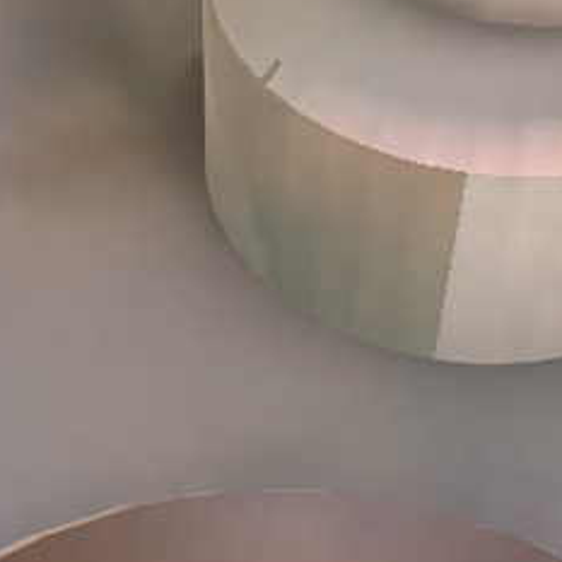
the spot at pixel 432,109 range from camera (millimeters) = 136
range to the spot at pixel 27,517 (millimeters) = 140
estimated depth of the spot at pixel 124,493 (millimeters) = 142
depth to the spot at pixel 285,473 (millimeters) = 144
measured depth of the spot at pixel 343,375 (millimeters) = 152
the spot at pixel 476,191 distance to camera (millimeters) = 135
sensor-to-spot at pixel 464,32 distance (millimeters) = 143
